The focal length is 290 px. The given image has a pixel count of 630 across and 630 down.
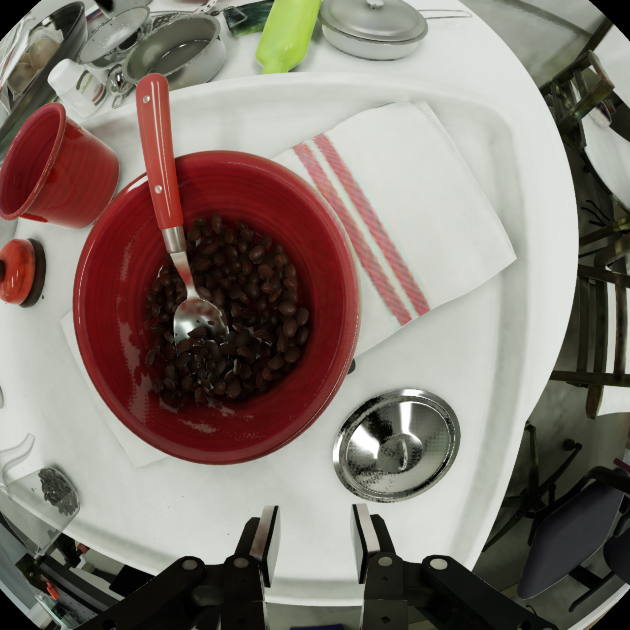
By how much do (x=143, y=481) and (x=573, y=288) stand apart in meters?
0.424

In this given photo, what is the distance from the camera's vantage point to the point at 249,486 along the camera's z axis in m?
0.192

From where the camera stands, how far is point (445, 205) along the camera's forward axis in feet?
0.528

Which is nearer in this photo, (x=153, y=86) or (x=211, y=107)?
(x=153, y=86)

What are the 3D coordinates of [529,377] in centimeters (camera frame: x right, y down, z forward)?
(14.8, 4.3, 15.7)

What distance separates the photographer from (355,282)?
0.406 ft

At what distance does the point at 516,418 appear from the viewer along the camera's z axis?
0.160m

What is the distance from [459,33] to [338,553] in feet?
1.758

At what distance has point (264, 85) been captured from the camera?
0.510 feet

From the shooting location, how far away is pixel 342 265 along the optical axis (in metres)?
0.126

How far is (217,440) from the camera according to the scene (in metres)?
0.139

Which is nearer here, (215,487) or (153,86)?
(153,86)

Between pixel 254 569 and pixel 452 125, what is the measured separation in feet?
0.946

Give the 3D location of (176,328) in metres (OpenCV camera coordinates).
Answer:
(-0.090, 0.009, 0.172)

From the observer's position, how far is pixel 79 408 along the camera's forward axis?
7.62 inches

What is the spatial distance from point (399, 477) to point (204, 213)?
0.228 meters

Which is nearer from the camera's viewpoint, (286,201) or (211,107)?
(286,201)

